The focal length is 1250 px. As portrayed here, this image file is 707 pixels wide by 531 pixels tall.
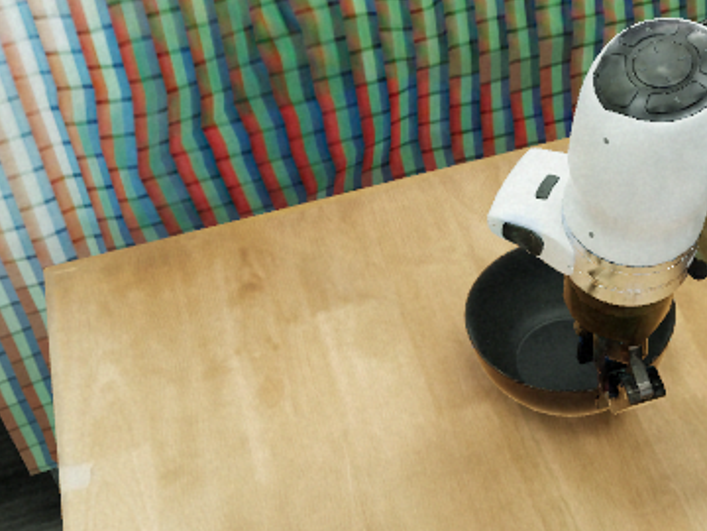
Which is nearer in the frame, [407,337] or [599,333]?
[599,333]

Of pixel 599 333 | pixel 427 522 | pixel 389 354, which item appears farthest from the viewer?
pixel 389 354

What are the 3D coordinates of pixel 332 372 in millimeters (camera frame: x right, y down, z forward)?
(-17, 91, 1079)

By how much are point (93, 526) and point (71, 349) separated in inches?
7.64

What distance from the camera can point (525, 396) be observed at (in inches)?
38.17

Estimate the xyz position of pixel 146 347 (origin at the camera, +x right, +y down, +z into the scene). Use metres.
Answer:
(-0.180, 0.071, 1.131)

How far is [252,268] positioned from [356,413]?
208 millimetres

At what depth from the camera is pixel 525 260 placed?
106.8cm

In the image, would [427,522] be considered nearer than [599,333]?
No

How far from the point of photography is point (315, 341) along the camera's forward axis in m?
1.11

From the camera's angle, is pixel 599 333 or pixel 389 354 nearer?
pixel 599 333

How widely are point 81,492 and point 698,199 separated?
0.57m

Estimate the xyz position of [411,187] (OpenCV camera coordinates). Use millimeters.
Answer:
(57, -76, 1235)

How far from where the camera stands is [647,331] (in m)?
0.82

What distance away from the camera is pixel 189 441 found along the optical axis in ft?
3.44

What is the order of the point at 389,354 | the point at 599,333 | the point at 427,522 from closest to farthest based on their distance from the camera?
the point at 599,333 < the point at 427,522 < the point at 389,354

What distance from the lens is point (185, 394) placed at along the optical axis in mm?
1086

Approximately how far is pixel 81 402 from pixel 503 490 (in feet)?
1.22

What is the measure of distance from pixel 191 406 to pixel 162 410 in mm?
25

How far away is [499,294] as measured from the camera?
3.500 feet

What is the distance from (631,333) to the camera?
0.81 metres

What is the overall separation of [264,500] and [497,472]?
183mm

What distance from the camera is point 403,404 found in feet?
3.42
